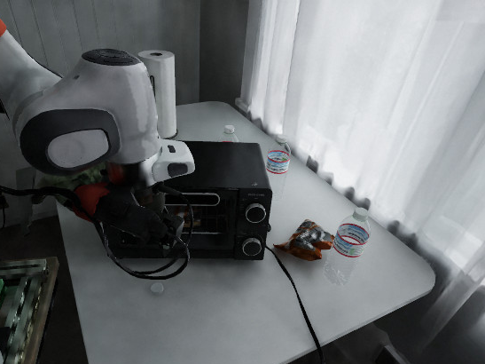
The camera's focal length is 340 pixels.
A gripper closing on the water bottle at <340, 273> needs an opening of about 6.1cm.
